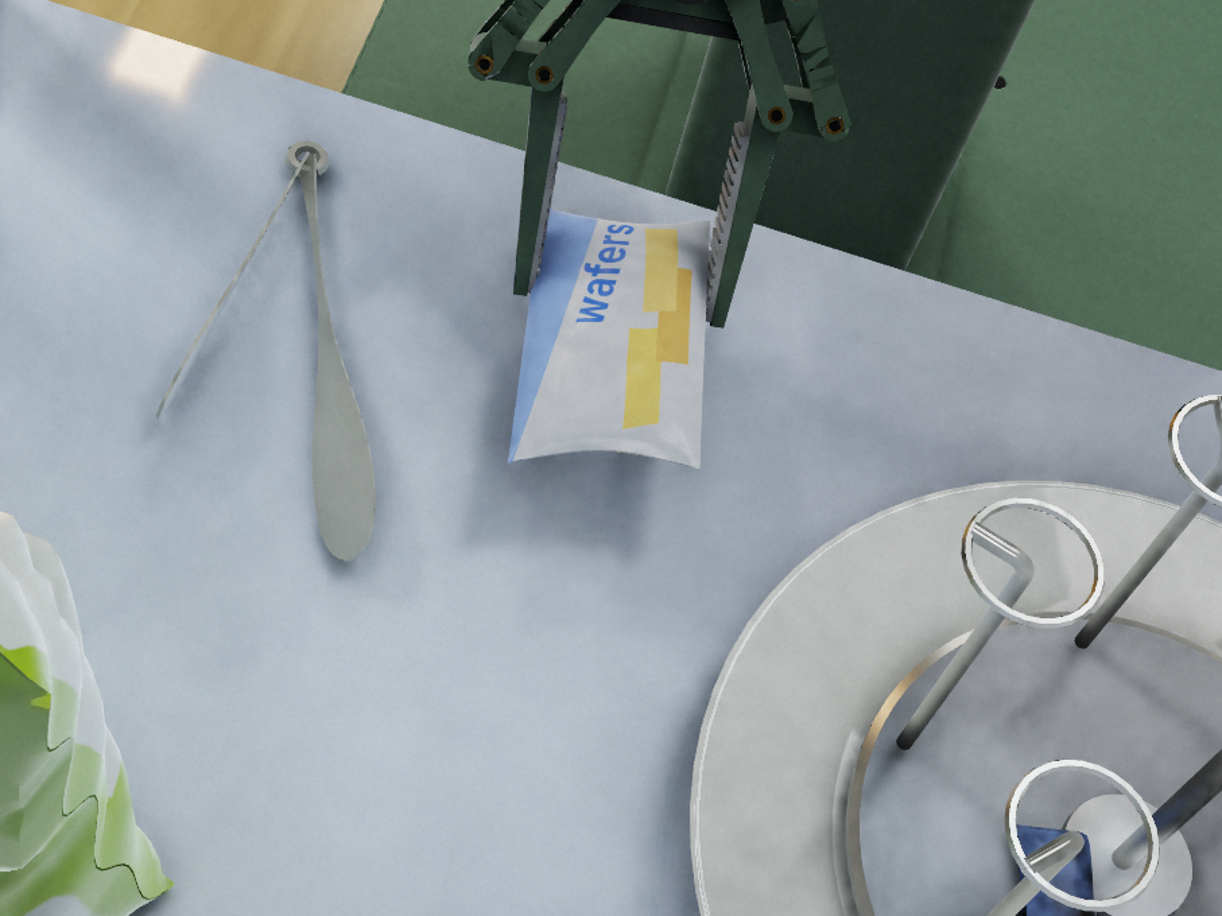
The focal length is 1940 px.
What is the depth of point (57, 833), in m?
0.455
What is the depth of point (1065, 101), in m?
1.228
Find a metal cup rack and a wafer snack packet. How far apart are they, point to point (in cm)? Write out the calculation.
Metal cup rack: at (1114, 711), depth ≈ 63.6 cm
Wafer snack packet: at (625, 311), depth ≈ 66.3 cm
Difference across the image ≈ 20.9 cm
Depth difference = 66.3 - 63.6 = 2.7 cm
Total distance = sqrt(difference across the image^2 + depth difference^2) = sqrt(20.9^2 + 2.7^2) = 21.1 cm
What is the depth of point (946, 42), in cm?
95.9
